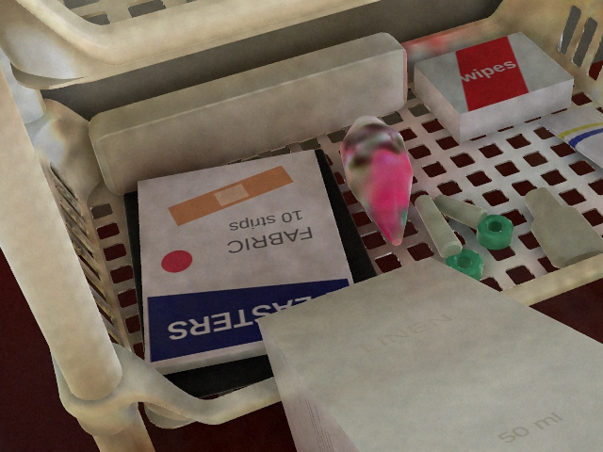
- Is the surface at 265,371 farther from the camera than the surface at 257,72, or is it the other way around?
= surface at 257,72
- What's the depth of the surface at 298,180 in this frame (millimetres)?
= 358
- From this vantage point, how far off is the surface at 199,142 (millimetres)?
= 373
